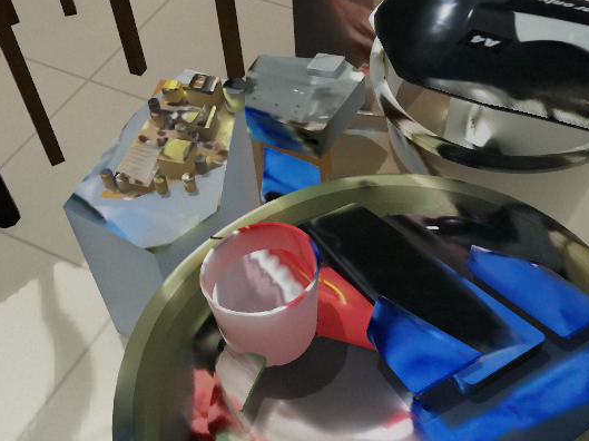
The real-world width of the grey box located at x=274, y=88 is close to 0.147 m.
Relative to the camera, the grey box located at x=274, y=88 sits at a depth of 0.868 m.
